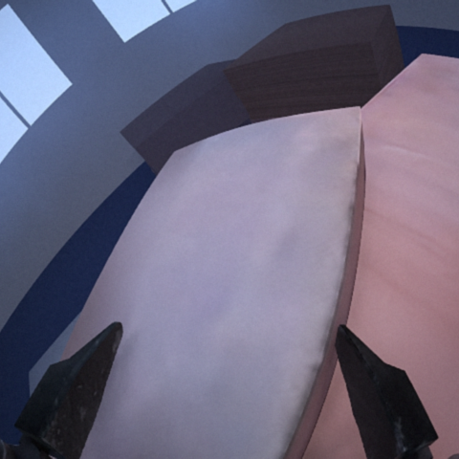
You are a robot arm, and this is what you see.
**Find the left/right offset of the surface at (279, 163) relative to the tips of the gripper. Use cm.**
right 2.7 centimetres

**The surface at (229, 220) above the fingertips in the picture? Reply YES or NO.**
YES

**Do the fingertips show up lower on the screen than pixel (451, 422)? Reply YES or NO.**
NO

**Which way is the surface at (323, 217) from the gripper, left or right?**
right

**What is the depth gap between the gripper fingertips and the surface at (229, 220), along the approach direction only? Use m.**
0.043 metres

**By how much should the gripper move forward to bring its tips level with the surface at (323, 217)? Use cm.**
1.6 centimetres

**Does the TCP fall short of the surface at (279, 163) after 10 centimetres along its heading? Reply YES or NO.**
NO

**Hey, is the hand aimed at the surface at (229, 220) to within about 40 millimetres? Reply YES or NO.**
YES

